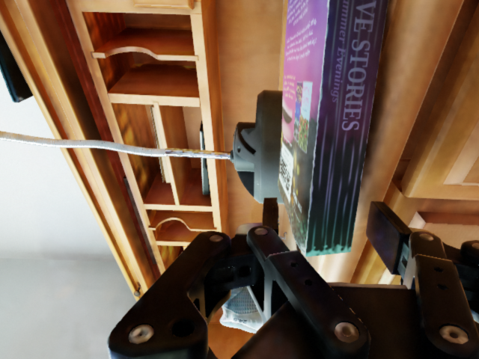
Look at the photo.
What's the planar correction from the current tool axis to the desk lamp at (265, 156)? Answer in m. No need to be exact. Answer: Left 0.03 m; down 0.02 m.
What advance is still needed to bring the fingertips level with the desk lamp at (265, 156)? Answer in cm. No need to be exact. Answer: Approx. 20 cm.
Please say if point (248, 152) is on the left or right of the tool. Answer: Left.
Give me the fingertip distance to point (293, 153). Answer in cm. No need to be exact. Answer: Approx. 4 cm.
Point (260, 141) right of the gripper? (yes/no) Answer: No.
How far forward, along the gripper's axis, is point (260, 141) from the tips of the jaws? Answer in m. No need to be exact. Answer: Approx. 0.20 m.
